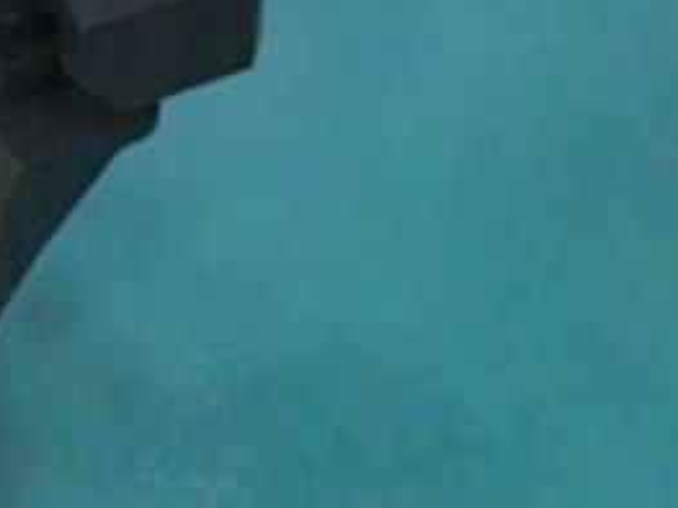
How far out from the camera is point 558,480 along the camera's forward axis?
1.239 feet

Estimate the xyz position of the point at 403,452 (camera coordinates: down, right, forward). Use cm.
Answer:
(4.8, 1.5, 36.9)

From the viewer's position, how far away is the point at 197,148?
404 millimetres

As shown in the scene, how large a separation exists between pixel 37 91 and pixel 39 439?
0.110 meters

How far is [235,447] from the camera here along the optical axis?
1.170 feet

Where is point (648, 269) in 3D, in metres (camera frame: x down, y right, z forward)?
(0.004, 0.085, 0.426)

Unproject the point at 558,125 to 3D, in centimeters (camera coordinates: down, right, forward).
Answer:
(-3.7, 6.3, 44.7)

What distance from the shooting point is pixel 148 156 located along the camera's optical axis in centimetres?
39.8

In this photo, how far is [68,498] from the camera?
1.106ft

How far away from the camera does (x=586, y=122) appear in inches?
17.76

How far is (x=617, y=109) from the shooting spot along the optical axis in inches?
18.03

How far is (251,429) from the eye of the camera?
0.361 metres

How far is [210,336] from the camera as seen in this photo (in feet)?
1.221
